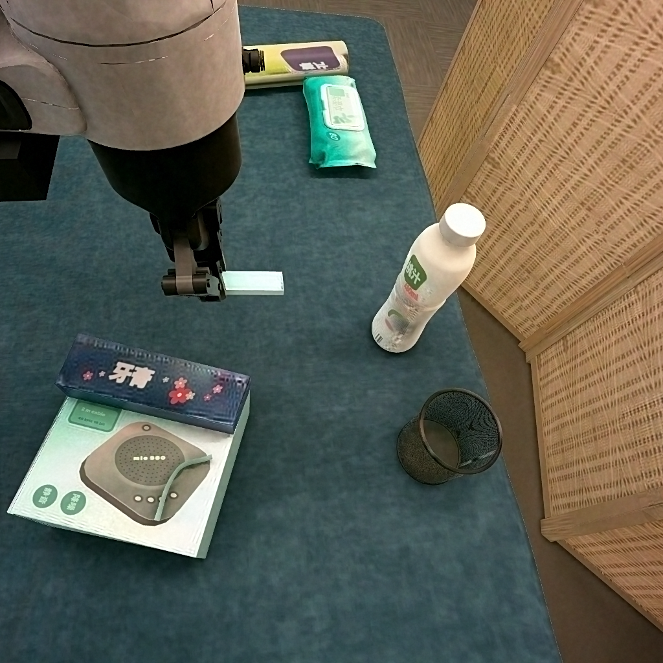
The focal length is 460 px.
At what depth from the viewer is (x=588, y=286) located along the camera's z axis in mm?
1232

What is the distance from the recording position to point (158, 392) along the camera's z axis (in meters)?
0.409

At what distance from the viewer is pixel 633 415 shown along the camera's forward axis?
40.71 inches

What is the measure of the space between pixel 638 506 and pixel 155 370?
3.380ft

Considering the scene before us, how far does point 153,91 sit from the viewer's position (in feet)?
0.580

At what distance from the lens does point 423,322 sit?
548 mm

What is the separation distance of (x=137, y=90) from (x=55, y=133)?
0.049 metres

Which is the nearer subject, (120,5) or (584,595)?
(120,5)

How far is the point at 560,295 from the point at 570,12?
69.0 cm

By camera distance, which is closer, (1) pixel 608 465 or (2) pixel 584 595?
(1) pixel 608 465

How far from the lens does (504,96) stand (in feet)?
3.640

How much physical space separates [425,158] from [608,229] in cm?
80.1

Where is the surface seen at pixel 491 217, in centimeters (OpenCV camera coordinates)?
(46.4, -33.1, 134.1)

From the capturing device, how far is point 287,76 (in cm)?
78.5

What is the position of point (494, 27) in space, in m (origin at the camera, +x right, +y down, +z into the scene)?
(0.434, -0.811, 1.230)

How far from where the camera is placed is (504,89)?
1.127 metres

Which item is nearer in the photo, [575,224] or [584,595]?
[575,224]
